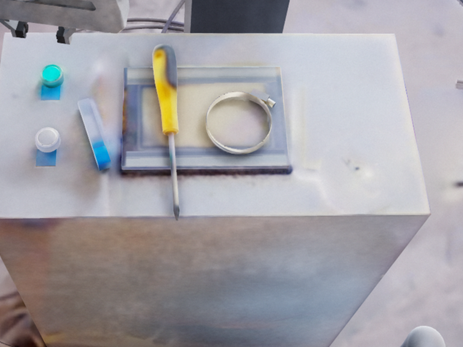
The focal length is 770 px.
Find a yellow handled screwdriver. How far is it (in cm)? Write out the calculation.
Pixel: (163, 69)
Endpoints: (163, 43), (176, 220)
Span in the image = √((176 - 163)² + (220 - 43)²) = 177 px
Real span ≈ 22.2 cm
Depth = focal length · real span / span in the image = 770 · 22.2 / 177 = 96.6 cm
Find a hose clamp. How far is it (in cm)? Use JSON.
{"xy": [254, 97], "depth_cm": 93.9}
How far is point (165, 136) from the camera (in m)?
0.918
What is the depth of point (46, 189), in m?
0.883
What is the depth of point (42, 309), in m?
1.168
